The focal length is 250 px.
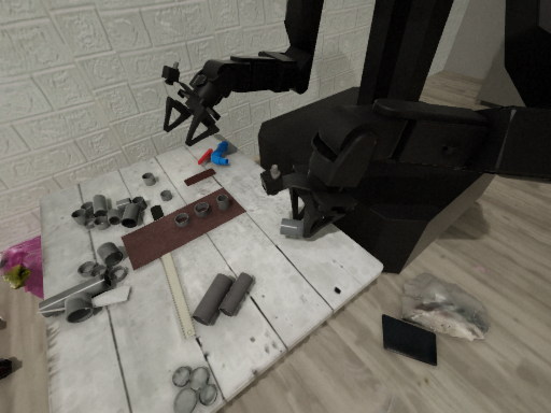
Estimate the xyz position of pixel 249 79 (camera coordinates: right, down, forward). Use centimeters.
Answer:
(-6.6, -32.1, 63.9)

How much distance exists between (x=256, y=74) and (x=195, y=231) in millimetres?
430

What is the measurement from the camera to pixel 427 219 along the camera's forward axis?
0.538m

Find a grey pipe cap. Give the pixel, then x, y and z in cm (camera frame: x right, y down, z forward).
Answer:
(182, 372), at (-11.8, 21.0, 32.1)

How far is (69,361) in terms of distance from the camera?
34.4 cm

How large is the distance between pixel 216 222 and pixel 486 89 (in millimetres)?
1647

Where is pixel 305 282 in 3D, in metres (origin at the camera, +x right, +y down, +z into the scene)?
(0.048, 0.123, 0.411)

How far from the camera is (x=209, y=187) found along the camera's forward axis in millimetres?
593

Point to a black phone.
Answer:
(400, 342)

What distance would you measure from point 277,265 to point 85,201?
47.1cm

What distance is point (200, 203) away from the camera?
0.532 m

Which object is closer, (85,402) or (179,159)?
(85,402)

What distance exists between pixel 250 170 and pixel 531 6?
0.525 m

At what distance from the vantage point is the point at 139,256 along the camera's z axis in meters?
0.459

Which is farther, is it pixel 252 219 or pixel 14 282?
pixel 14 282

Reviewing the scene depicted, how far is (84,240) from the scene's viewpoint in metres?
0.496

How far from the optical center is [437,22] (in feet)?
1.839

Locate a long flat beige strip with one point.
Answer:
(184,308)

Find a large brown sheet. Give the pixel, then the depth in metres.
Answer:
[147, 250], 0.469 metres

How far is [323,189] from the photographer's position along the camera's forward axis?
368 mm

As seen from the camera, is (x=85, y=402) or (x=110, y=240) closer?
(x=85, y=402)
